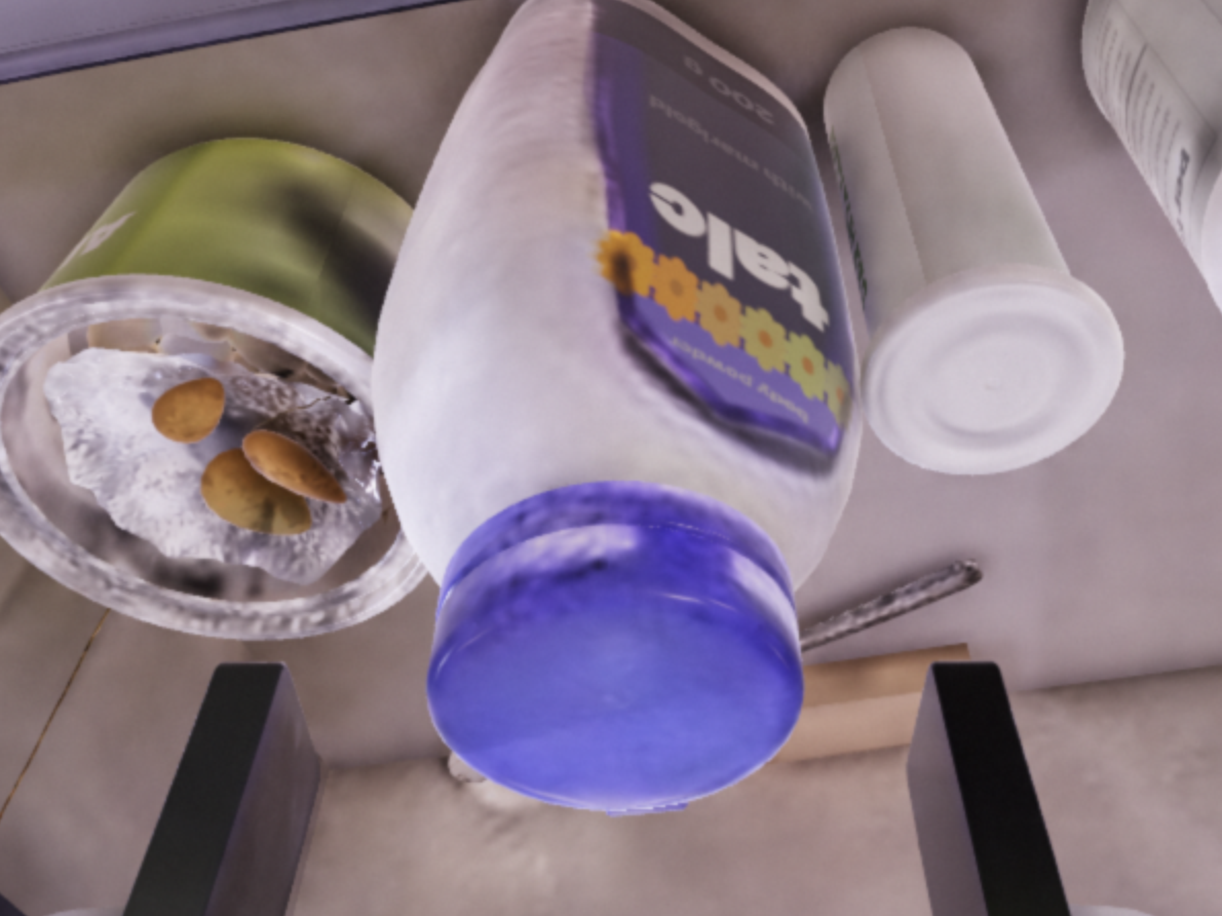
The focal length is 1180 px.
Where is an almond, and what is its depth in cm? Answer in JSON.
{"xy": [278, 467], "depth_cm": 21.1}
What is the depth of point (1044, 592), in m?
0.317
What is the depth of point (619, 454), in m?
0.128
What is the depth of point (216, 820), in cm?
10.8
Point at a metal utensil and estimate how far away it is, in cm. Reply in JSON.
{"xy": [949, 578], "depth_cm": 30.6}
